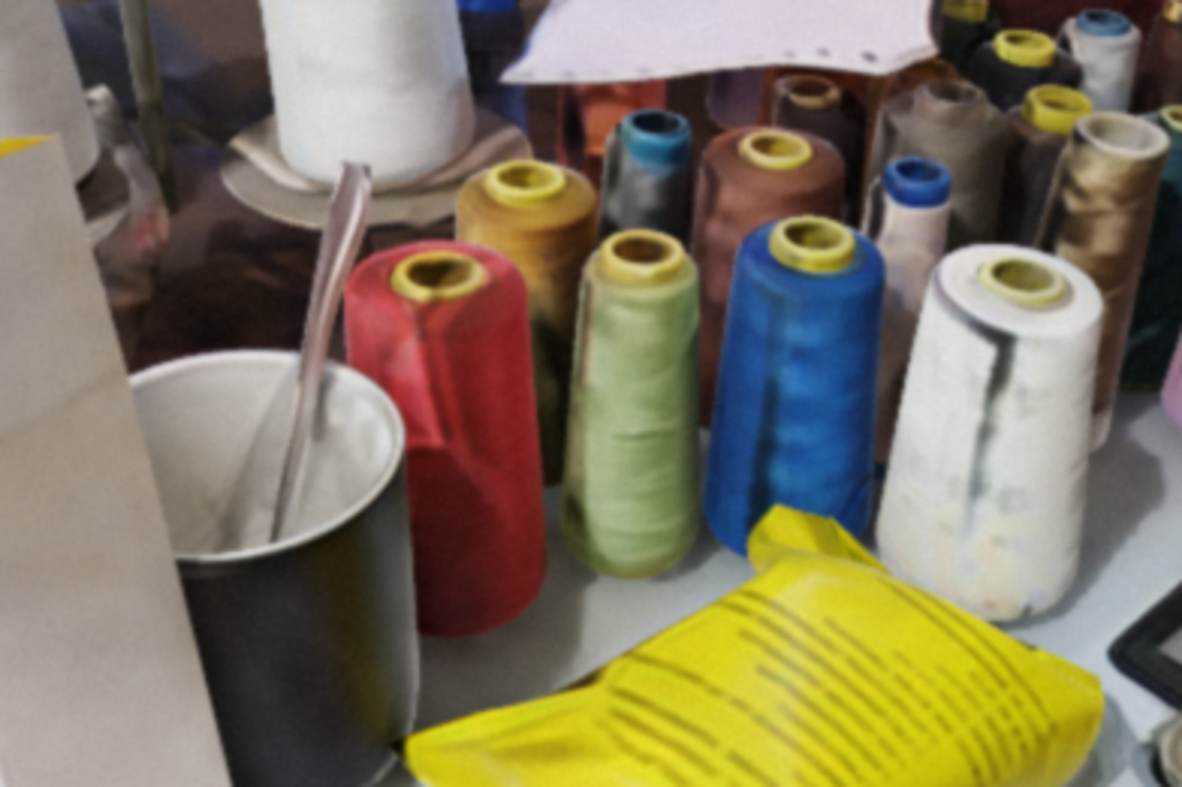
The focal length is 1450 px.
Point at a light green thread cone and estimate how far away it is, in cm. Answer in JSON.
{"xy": [628, 511], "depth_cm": 42.9}
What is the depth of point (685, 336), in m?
0.411
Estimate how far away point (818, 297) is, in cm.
40.5
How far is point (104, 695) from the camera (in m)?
0.296
